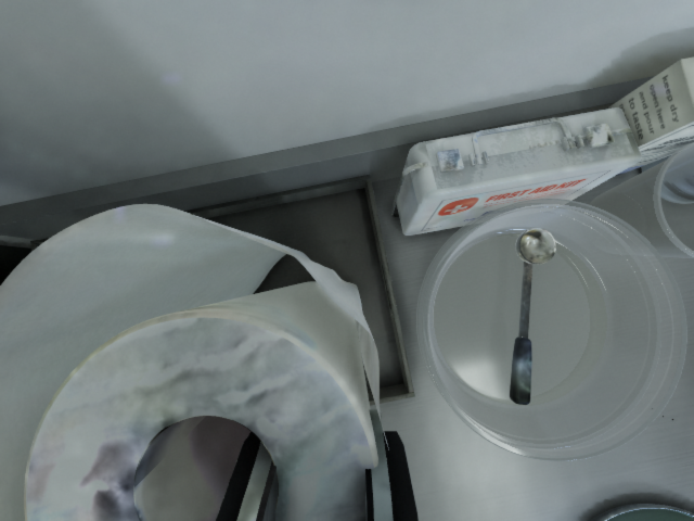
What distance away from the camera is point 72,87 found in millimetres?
171

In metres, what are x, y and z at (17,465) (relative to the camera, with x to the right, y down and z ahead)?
(-0.119, 0.074, 0.108)

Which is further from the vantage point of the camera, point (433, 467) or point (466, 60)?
point (433, 467)

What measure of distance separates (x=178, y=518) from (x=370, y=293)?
29.8cm

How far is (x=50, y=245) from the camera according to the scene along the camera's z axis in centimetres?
9.2

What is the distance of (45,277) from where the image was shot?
10.1 centimetres

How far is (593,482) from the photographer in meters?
0.368

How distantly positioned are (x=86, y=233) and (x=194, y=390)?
0.063 meters

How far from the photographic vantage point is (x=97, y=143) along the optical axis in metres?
0.227

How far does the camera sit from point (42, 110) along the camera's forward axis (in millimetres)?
183

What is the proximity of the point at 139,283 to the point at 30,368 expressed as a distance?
1.93 inches

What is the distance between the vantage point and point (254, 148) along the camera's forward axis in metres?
0.281

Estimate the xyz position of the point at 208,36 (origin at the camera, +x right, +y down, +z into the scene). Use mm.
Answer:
(-72, -117, 156)

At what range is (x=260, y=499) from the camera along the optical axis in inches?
3.10

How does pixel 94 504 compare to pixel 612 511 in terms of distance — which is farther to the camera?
pixel 612 511

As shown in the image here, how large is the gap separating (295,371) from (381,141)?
0.854 ft

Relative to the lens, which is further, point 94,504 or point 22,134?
point 22,134
